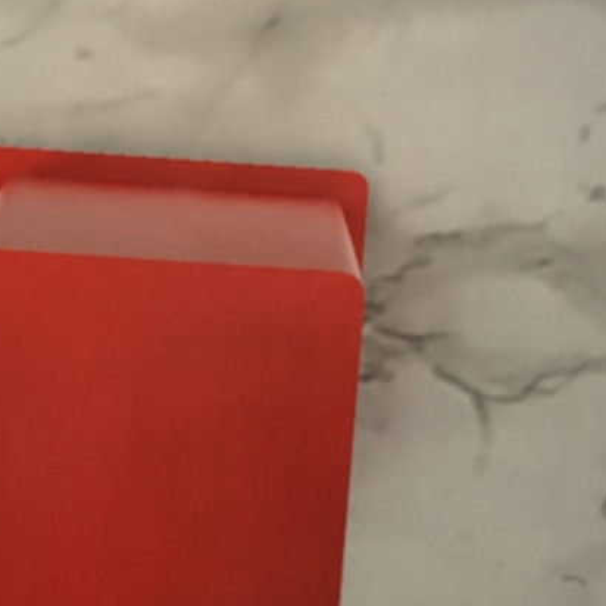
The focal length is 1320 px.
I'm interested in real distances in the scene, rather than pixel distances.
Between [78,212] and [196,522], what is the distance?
67 mm

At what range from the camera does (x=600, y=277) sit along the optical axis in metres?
0.316

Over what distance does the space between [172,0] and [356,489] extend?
0.123m

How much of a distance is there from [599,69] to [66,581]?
6.78 inches

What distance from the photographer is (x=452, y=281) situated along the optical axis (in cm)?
31.3

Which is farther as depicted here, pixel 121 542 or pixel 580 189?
pixel 580 189

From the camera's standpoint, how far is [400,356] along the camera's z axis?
12.41 inches

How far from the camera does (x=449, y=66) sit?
0.305m

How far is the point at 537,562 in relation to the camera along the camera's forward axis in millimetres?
326

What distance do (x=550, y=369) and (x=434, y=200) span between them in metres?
0.050

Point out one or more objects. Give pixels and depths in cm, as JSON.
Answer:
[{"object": "red bin", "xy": [183, 522], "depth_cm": 22.1}]

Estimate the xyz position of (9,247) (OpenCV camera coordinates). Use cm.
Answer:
(-4.8, -0.9, 21.2)

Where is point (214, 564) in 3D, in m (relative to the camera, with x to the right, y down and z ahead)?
(-0.015, 0.043, 0.223)

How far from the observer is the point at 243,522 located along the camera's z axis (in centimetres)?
22.2

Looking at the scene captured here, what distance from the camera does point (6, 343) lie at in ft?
0.701

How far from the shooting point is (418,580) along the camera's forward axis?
32.4cm
